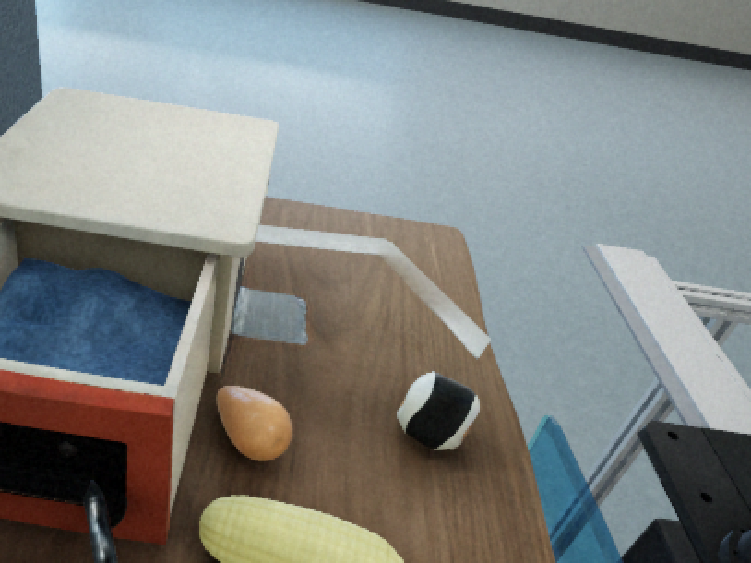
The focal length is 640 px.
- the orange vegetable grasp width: 0.03m
